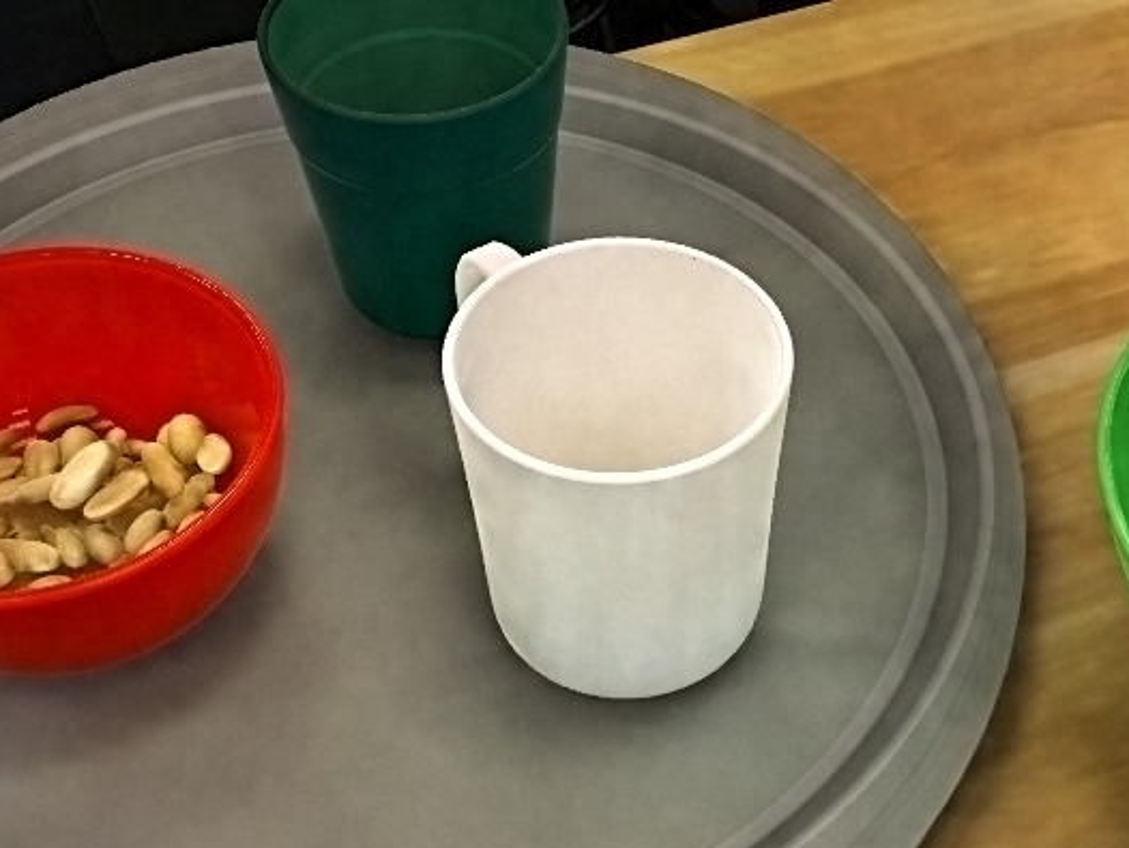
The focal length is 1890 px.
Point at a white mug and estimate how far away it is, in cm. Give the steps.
Pixel: (587, 361)
Edge pixels: (618, 238), (618, 697)
Size in the image = 697 − 238 = 459 px
True size ≈ 10.2 cm
Distance from the camera = focal length × true size / size in the image = 1890 × 10.2 / 459 = 42.0 cm
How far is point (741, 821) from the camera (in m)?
0.420
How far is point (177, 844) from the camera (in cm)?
41.2
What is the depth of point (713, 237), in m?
0.543
